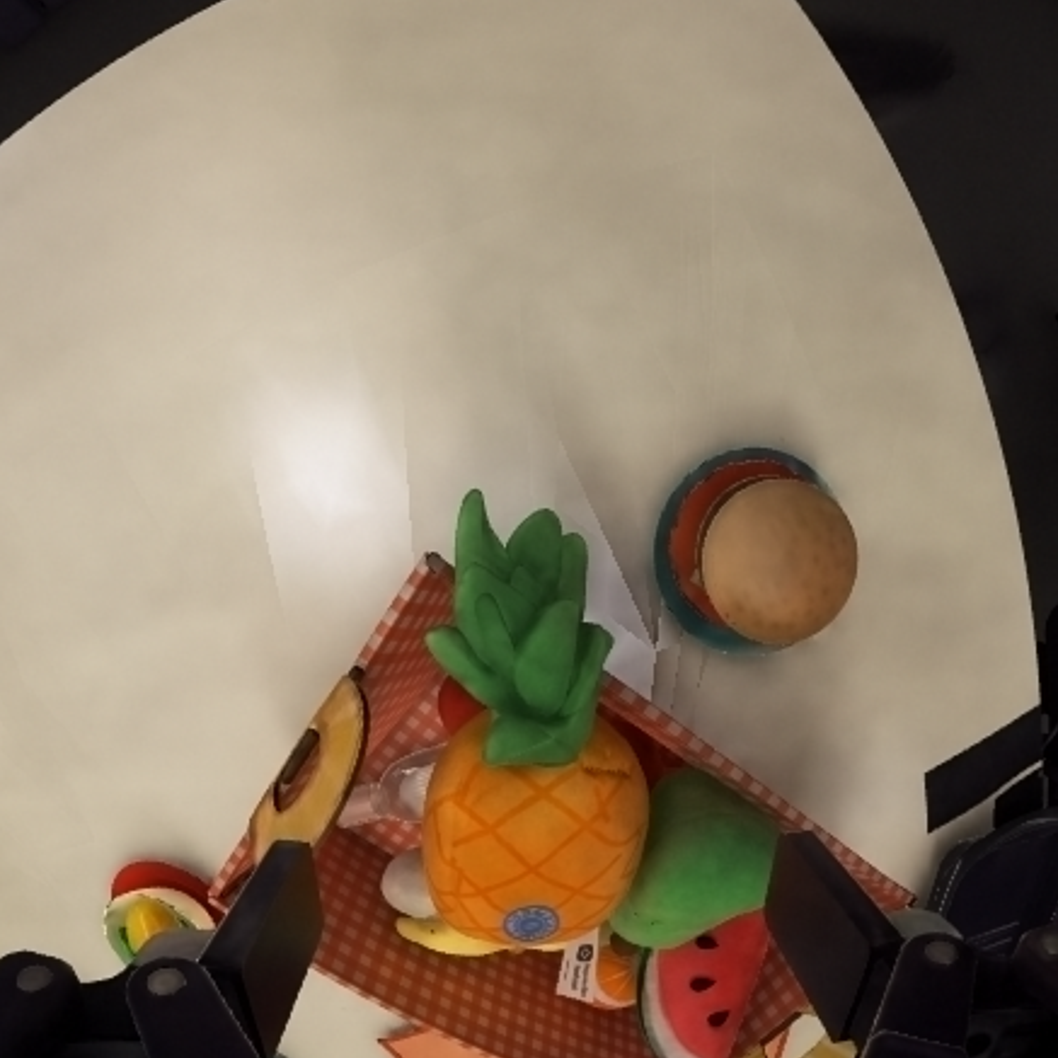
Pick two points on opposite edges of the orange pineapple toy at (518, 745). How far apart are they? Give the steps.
Physical size ≈ 6.2 cm
Endpoints: (448, 744), (631, 747)
Apparent size = √((631 - 448)² + (747 - 744)²) = 183 px
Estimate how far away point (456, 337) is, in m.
0.287
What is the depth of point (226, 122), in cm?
26.7
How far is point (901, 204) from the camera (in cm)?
27.1
